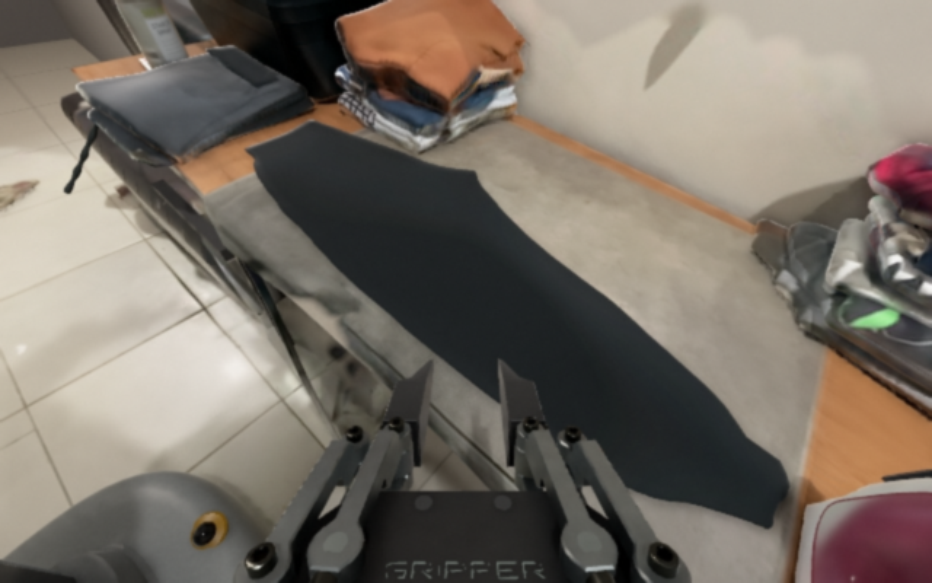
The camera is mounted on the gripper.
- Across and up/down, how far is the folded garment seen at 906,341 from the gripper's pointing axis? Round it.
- The gripper should go 0.37 m right and 0.04 m down.
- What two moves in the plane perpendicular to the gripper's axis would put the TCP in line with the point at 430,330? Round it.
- The alignment correction needed for the point at 430,330 in gripper coordinates is 0.03 m left and 0.04 m down.
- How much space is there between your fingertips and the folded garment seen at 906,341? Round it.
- Something like 0.39 m.
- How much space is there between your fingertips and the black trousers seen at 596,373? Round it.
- Something like 0.17 m.
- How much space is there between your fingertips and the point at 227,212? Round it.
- Something like 0.37 m.
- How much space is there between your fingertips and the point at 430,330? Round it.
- Something like 0.14 m.
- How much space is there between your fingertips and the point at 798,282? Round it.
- Something like 0.41 m.
